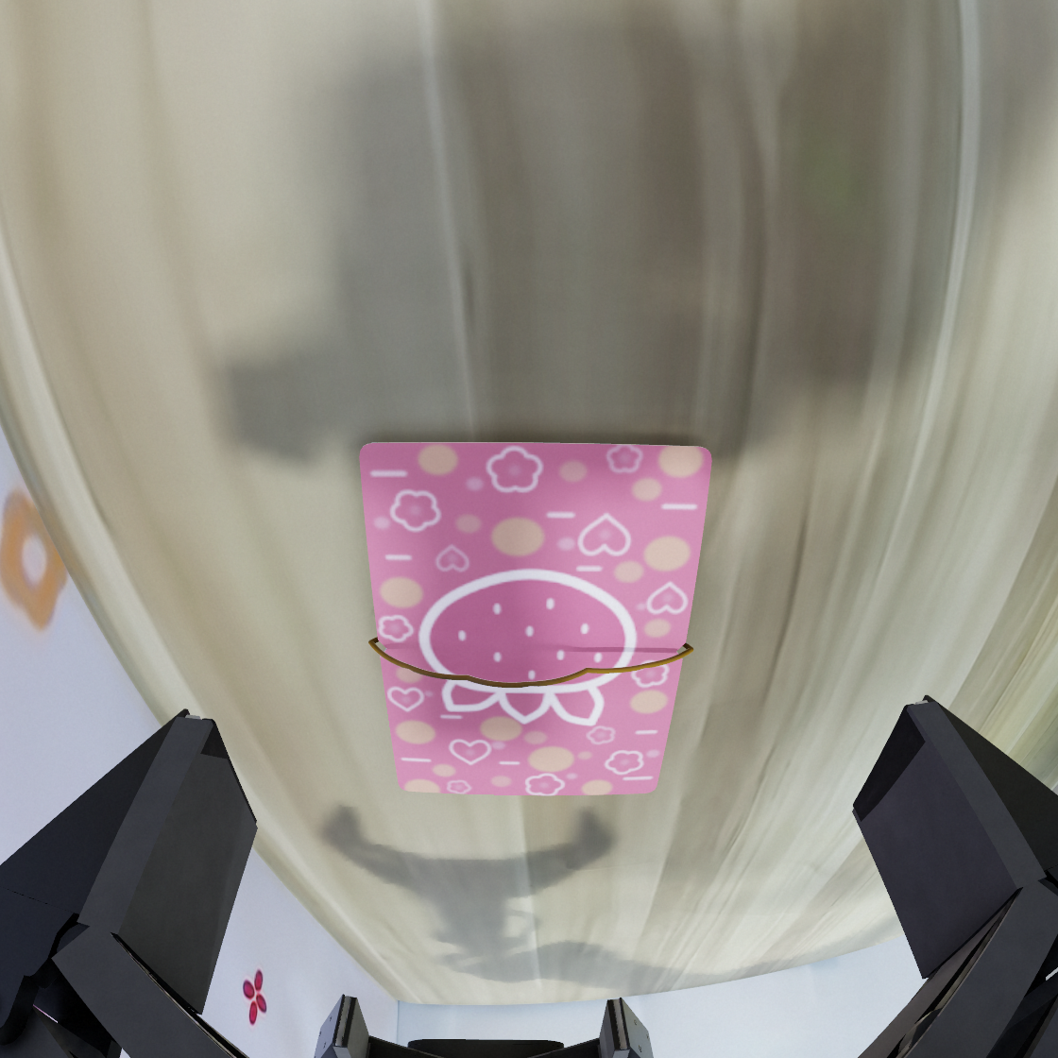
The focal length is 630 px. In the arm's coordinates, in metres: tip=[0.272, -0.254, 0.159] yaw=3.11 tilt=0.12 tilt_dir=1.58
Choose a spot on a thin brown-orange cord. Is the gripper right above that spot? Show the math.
Thin brown-orange cord: pixel (515, 685)
Going straight down, the gripper lands at: (541, 477)
Error right in the picture ≈ -0.007 m
Error up in the picture ≈ -0.054 m
Picture right, in the arm's axes = (cos(yaw), sin(yaw)) = (cos(3.11), sin(3.11)) = (-1.000, 0.032)
Picture up, in the arm's axes = (-sin(yaw), cos(yaw)) = (-0.032, -1.000)
Move = error right × picture right + error up × picture up = -0.007 × (-1.000, 0.032) + (-0.054) × (-0.032, -1.000) = (0.009, 0.054) m
New position = tip + move = (0.272, -0.254) + (0.009, 0.054) = (0.281, -0.200) m
Distance to move = √(0.009² + 0.054²) = 0.055 m
Lined up (within 0.02 m)? 0.055 ≥ 0.02, so no
